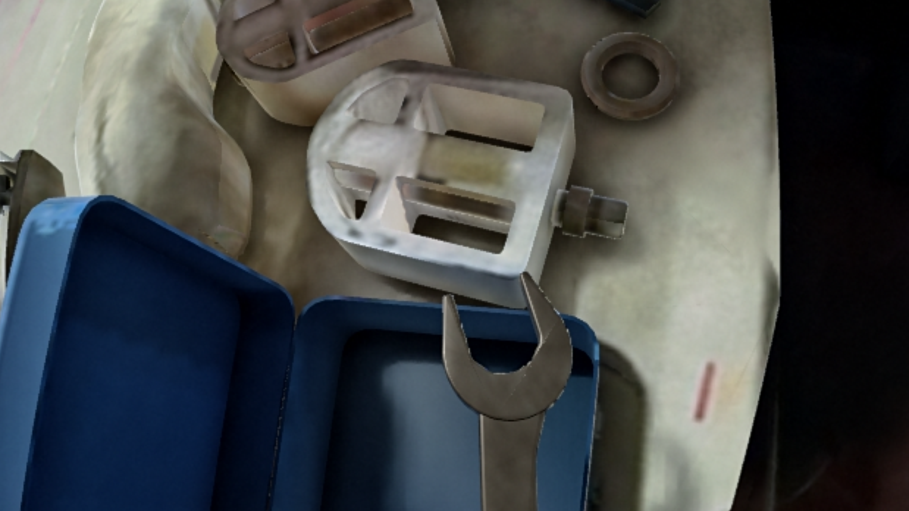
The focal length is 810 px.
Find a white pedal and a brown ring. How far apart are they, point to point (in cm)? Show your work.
White pedal: pixel (389, 171), depth ≈ 25.2 cm
Brown ring: pixel (671, 68), depth ≈ 27.7 cm
Gap across the image ≈ 10.7 cm
Depth gap = 27.7 − 25.2 = 2.5 cm
Straight-line distance = √(gap across the image² + depth gap²) = √(10.7² + 2.5²) = 11.0 cm
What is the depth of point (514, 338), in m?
0.257
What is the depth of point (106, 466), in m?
0.186
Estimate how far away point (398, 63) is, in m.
0.262
